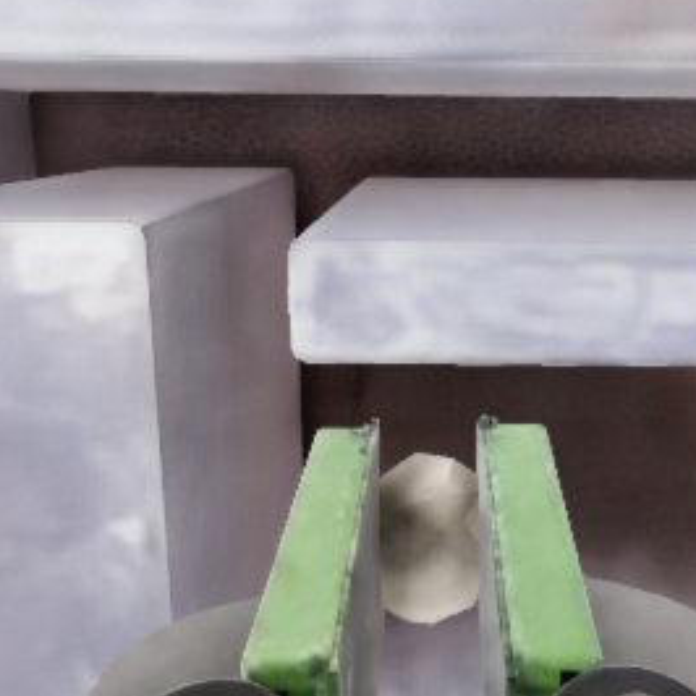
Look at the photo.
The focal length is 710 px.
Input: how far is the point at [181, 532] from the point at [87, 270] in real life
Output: They're about 0.042 m apart.
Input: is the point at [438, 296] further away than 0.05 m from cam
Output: yes
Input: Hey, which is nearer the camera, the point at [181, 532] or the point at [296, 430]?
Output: Going with the point at [181, 532].
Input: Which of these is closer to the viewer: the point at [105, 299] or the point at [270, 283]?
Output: the point at [105, 299]
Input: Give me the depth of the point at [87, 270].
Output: About 0.097 m from the camera.
